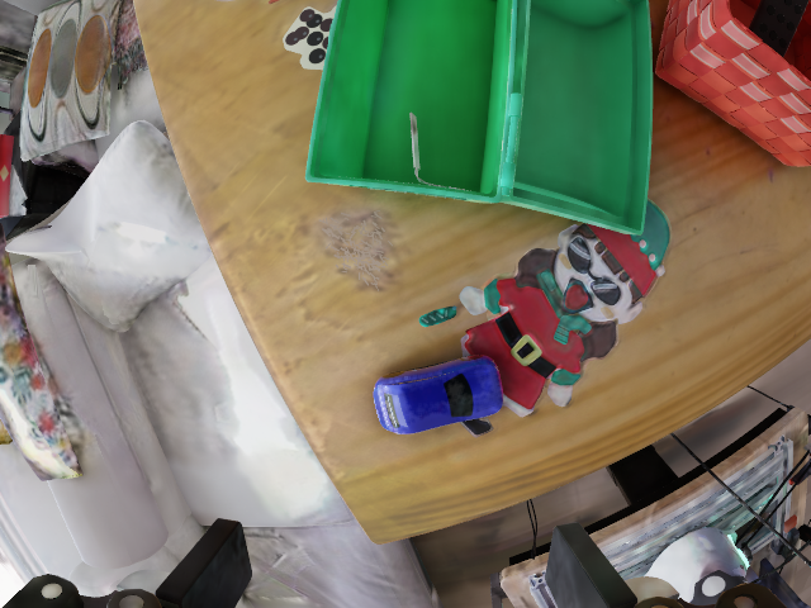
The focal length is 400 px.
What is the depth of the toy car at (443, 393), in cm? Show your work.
Physical size ≈ 6.7 cm
Opposite edges: (376, 409), (500, 381)
Apparent size = sqrt((500 - 376)^2 + (409 - 381)^2) = 127 px
Distance from the camera = focal length * physical size / apparent size = 400 * 6.7 / 127 = 21.1 cm
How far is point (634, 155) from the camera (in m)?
0.163
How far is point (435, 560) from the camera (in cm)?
130.2
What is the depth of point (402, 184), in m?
0.148
